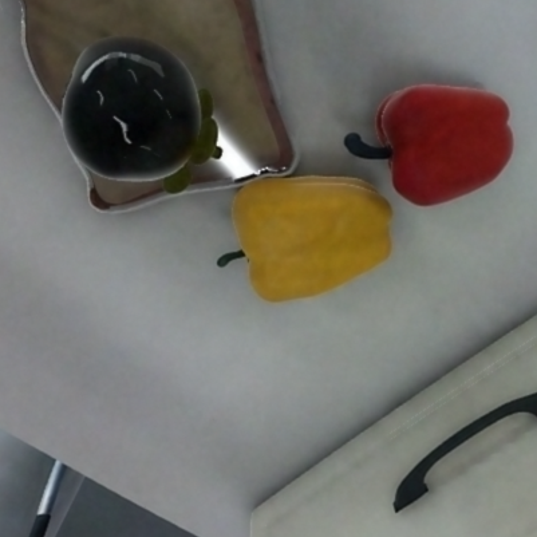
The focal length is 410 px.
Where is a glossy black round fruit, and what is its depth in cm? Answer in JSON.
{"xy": [146, 134], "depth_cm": 17.2}
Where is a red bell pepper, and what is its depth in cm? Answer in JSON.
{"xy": [449, 129], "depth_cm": 20.2}
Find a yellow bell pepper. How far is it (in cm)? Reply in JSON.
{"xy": [326, 213], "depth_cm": 21.2}
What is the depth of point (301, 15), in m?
0.226
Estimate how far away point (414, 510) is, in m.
0.262
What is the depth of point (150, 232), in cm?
25.9
